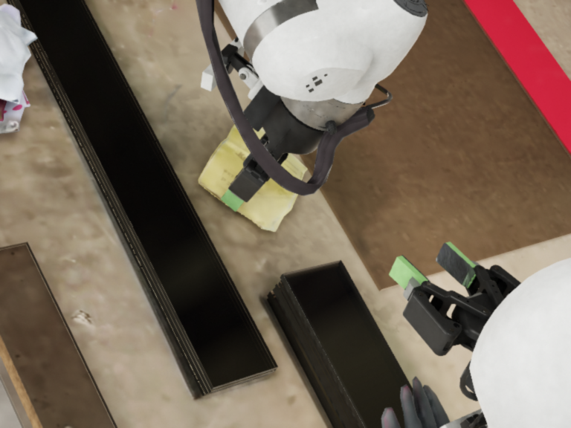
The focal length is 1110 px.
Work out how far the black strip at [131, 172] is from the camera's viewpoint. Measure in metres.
1.243

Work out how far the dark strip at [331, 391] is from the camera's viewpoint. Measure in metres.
1.195

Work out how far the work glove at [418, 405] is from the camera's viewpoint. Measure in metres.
1.166

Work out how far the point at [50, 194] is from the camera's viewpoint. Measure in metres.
1.197

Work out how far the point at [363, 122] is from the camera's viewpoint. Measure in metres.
1.178

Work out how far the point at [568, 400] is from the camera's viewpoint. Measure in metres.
0.458

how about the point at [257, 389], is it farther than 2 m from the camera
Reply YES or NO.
NO

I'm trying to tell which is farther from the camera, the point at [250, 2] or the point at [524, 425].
point at [250, 2]

